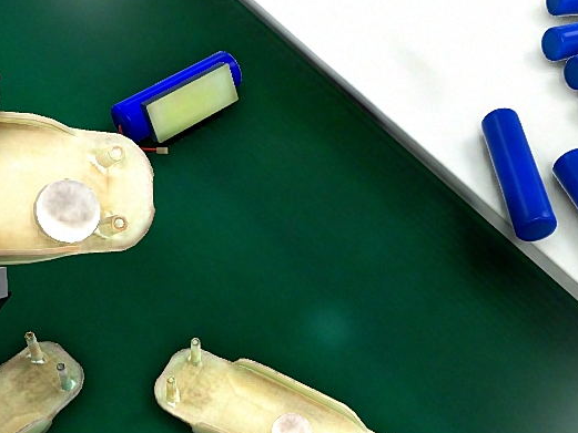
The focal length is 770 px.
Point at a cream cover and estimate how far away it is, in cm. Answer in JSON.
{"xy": [26, 154], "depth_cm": 17.6}
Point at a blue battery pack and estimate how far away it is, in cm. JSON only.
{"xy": [212, 93], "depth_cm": 36.5}
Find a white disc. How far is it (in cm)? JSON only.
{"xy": [66, 210], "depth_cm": 17.8}
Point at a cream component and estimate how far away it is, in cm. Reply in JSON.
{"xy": [194, 387], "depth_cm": 29.2}
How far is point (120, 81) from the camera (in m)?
0.386
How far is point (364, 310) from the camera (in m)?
0.326
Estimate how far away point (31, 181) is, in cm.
17.6
